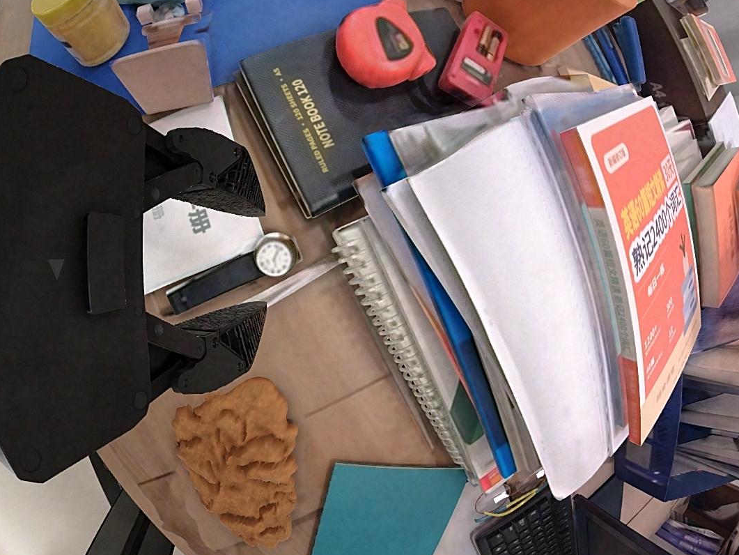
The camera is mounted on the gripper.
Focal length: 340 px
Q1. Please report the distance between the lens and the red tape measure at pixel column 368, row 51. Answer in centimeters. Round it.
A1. The depth is 21 cm.

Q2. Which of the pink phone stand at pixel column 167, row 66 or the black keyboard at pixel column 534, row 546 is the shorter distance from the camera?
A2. That's the pink phone stand.

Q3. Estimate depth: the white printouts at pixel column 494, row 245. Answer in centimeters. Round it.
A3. Depth: 19 cm.

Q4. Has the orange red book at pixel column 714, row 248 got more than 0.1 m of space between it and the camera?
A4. Yes.

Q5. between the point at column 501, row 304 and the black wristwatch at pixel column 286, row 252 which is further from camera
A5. The black wristwatch at pixel column 286, row 252 sits farther back.

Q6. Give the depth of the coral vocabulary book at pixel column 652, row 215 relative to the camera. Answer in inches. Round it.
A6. Around 7 in.

